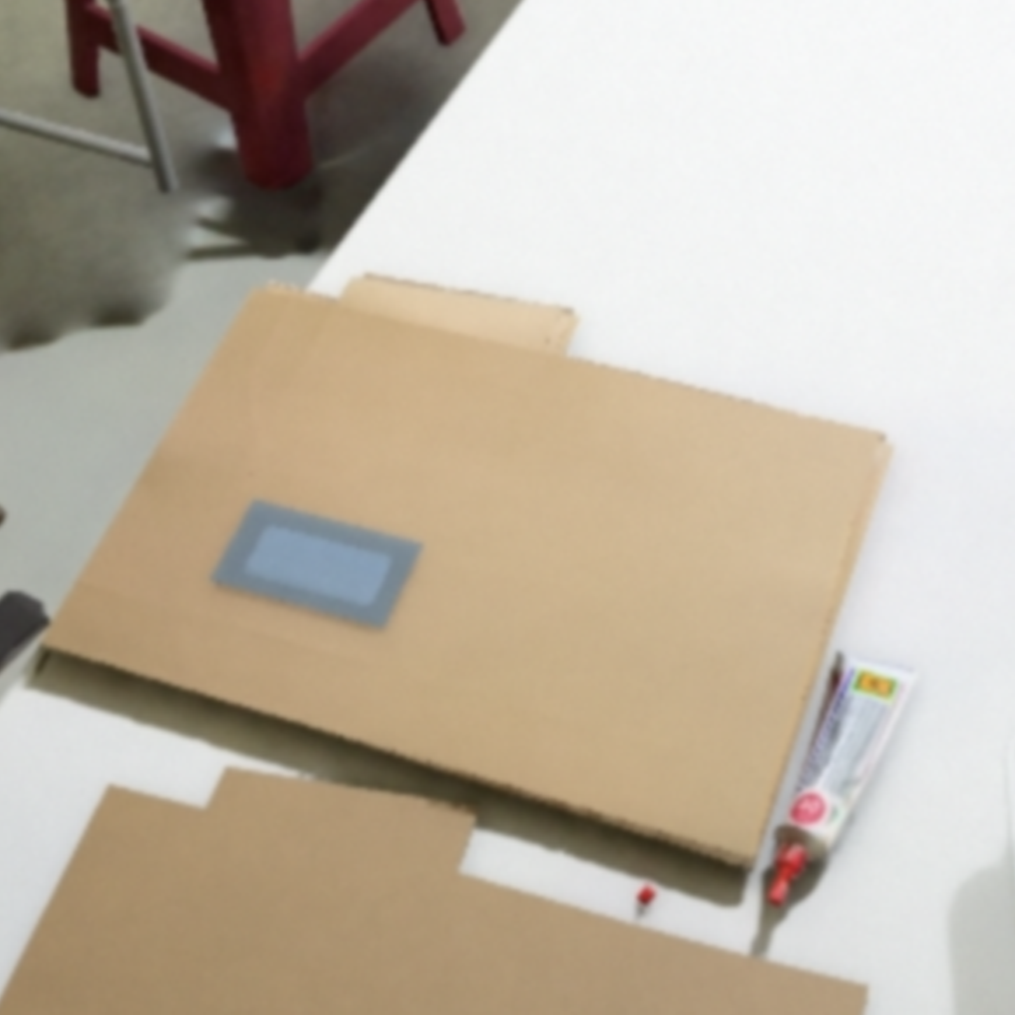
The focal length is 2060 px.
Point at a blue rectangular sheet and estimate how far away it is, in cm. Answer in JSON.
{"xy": [299, 572], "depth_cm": 102.9}
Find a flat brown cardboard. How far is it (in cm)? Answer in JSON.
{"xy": [621, 656], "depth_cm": 98.5}
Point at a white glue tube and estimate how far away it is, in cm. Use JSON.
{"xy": [845, 761], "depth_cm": 93.8}
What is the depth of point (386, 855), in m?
0.936
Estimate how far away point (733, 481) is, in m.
1.052
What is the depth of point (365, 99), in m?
2.438
